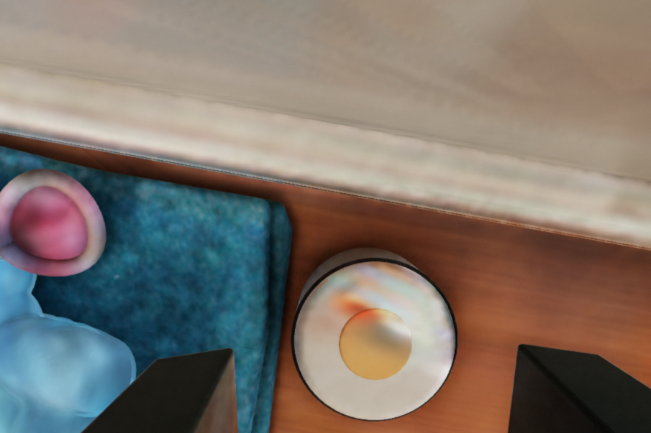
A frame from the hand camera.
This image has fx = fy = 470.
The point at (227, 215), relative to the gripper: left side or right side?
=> Left, judging by the image.
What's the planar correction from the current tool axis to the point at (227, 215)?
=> Go 3.0 centimeters to the left and 2.7 centimeters up.
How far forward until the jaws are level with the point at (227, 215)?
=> 3.1 centimeters in the pointing direction.
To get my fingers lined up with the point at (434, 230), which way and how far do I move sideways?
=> Maybe 1.7 centimeters to the right.
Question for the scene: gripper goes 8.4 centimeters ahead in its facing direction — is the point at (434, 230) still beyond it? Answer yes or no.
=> No.
